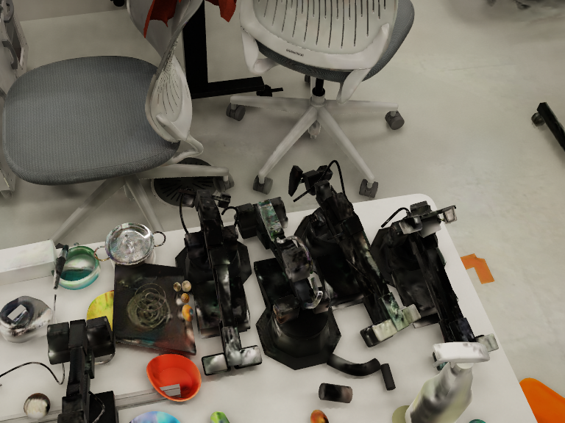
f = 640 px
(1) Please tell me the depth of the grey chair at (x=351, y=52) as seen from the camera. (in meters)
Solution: 1.84
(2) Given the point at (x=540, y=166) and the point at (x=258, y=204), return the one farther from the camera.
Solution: point at (x=540, y=166)
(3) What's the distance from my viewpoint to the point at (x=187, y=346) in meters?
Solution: 1.18
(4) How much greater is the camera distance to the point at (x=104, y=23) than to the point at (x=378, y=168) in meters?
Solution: 0.43
